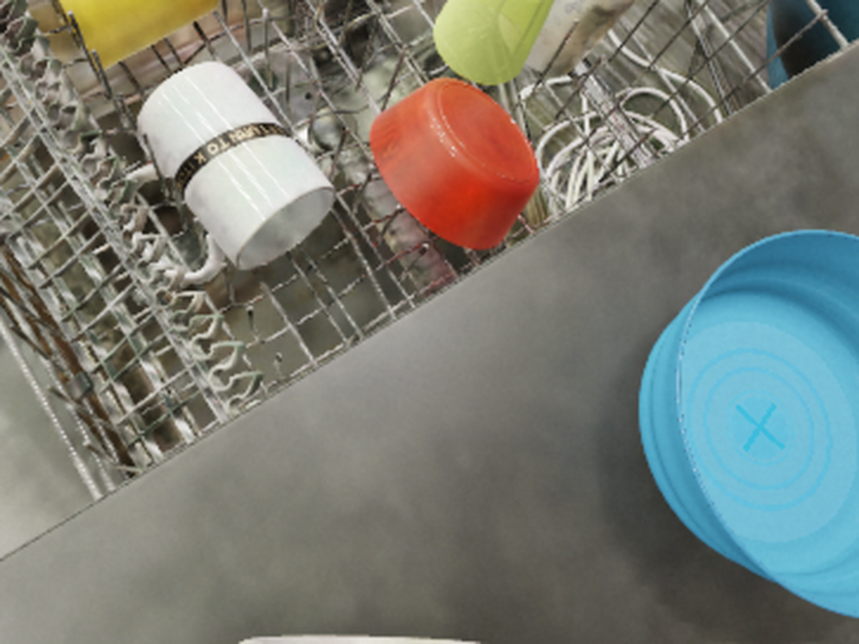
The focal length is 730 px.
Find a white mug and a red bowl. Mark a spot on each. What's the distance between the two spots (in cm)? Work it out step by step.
White mug: pixel (209, 138), depth ≈ 45.6 cm
Red bowl: pixel (469, 181), depth ≈ 44.0 cm
Offset in the image plane ≈ 16.4 cm
Depth offset = 45.6 − 44.0 = 1.6 cm
Total distance = √(offset in the image plane² + depth offset²) = √(16.4² + 1.6²) = 16.5 cm
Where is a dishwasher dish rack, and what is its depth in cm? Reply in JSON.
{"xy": [346, 112], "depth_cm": 56.7}
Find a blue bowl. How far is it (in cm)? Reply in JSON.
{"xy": [843, 446], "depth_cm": 27.2}
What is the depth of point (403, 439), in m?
0.247
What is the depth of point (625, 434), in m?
0.262
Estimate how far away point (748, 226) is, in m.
0.295
